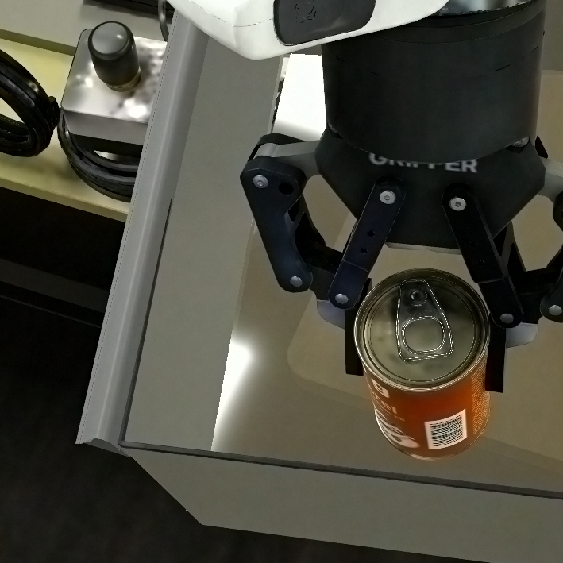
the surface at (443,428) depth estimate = 0.46 metres
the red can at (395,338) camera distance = 0.43 metres
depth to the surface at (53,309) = 1.67 metres
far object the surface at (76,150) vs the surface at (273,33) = the surface at (76,150)
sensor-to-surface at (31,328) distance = 1.80 metres
